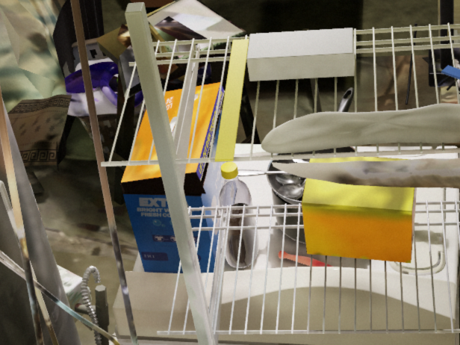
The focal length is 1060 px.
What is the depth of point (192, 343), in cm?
214.1
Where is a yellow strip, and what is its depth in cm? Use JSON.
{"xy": [232, 98], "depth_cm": 157.5}
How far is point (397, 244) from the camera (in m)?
1.757
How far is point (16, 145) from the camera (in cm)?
196.9
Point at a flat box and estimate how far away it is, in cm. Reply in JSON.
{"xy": [312, 56], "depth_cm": 156.8}
